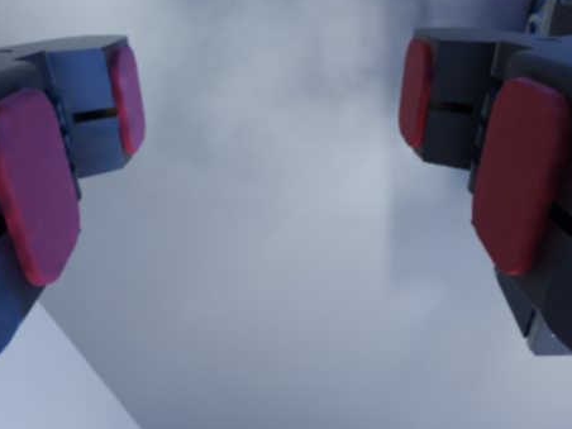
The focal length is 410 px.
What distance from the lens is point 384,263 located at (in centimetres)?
117.2

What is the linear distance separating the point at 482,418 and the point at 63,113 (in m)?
1.964

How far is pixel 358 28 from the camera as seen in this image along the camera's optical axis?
77.5 cm

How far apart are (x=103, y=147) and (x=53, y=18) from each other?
33.36 inches

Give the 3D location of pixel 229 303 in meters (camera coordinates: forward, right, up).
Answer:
(1.317, -0.181, -0.279)

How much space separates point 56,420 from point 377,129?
1.413 metres

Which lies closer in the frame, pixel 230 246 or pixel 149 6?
pixel 149 6

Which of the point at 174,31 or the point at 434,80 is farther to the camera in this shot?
the point at 174,31

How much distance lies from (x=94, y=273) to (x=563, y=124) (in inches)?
53.86

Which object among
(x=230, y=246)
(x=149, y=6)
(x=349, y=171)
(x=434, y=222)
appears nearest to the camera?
(x=149, y=6)

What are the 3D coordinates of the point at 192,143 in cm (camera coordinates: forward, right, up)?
(94.9, -21.8, 16.6)

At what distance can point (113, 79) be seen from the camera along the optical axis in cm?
12.3

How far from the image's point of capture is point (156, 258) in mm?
1203

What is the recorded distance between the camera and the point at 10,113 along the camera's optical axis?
6.4cm

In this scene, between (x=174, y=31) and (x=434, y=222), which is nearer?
(x=174, y=31)

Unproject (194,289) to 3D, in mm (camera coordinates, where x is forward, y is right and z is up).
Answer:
(1282, -287, -230)

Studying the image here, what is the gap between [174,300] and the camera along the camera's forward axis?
132.3 cm

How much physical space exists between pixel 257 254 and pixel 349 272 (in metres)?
0.269

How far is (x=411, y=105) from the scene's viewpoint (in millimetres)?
141

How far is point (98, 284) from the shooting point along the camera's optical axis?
4.231 ft

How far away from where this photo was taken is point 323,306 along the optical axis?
130.5cm

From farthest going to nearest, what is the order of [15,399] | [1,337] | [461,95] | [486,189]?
[15,399] > [461,95] > [486,189] > [1,337]

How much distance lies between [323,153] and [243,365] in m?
0.943
